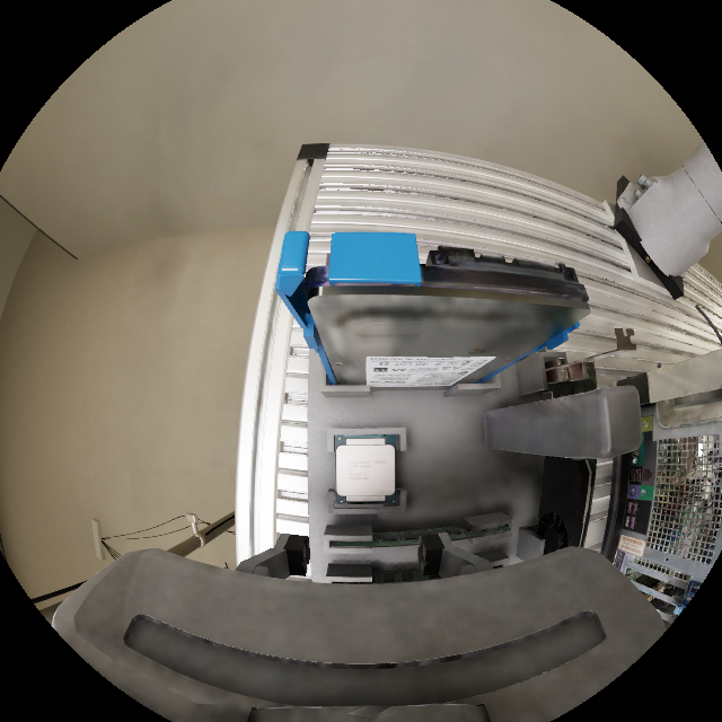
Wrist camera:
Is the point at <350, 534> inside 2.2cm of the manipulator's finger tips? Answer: no
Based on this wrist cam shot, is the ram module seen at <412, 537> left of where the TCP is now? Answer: no
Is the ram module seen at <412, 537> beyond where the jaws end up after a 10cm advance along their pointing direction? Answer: no
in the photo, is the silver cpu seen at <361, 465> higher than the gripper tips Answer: yes
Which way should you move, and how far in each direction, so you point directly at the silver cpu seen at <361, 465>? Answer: left by 0.1cm / up by 2.6cm
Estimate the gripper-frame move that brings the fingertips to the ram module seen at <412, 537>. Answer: right by 3.5cm / down by 2.6cm / forward by 4.5cm
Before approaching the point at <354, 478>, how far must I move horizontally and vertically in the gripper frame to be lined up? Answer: left by 0.6cm / up by 1.7cm
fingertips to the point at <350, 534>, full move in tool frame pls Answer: left by 0.9cm / down by 2.2cm / forward by 4.5cm
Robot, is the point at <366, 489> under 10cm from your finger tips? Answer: yes
